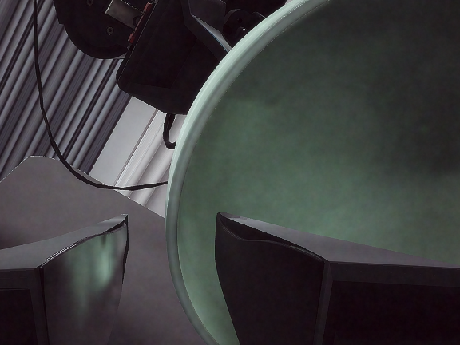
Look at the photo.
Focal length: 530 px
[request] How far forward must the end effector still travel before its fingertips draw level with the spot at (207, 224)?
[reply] 3.2cm.
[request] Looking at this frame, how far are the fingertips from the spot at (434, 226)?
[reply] 11.3cm.
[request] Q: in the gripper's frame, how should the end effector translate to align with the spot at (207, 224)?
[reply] Right 1.4cm; down 1.7cm.
